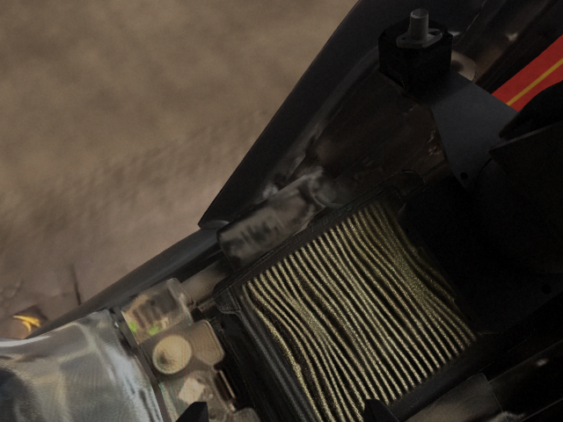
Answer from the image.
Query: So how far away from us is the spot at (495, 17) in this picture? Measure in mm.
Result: about 333 mm
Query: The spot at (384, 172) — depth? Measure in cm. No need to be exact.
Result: about 37 cm
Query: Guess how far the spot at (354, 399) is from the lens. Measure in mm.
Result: about 276 mm
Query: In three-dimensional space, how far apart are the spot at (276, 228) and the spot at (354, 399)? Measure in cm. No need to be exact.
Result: about 13 cm
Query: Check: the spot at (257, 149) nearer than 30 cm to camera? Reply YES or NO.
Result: NO
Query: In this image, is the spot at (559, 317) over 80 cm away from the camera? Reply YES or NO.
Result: NO
